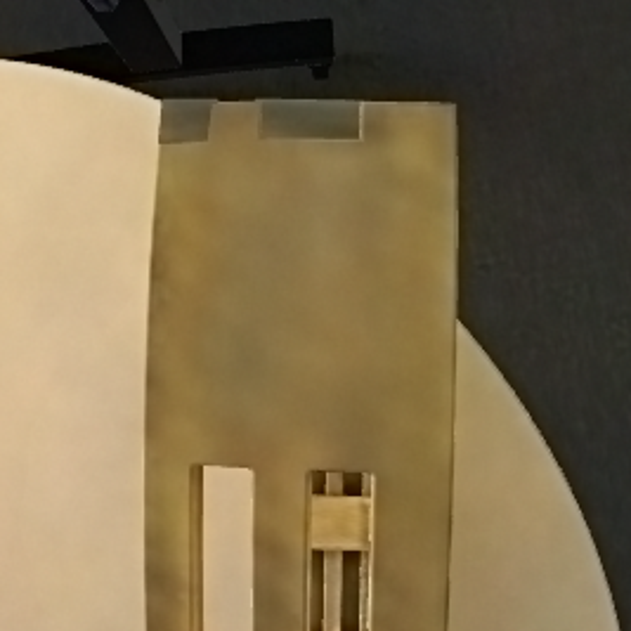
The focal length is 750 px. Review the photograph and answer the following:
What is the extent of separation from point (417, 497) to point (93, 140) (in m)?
0.379

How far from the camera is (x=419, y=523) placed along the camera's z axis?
12.3 cm

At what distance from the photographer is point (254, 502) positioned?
0.411 feet

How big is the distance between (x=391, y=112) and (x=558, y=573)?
14.30 inches

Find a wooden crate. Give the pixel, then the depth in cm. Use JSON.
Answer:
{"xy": [343, 258], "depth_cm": 12.6}

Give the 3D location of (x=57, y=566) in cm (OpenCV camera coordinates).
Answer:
(-15.9, 15.6, 42.7)

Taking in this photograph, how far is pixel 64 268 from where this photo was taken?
0.437m

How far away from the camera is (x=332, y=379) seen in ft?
0.411

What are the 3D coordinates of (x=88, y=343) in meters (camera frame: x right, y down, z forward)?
(-0.135, 0.018, 0.433)

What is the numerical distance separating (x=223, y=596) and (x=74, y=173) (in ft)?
0.885

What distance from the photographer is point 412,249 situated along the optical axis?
0.126 metres

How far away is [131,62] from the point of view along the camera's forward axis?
1.042m

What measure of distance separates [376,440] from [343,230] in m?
0.036

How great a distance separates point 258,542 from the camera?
0.125 meters

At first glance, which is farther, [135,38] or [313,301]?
[135,38]

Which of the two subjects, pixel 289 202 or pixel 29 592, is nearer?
pixel 289 202

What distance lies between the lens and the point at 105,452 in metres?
0.429

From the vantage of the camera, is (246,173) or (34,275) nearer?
(246,173)
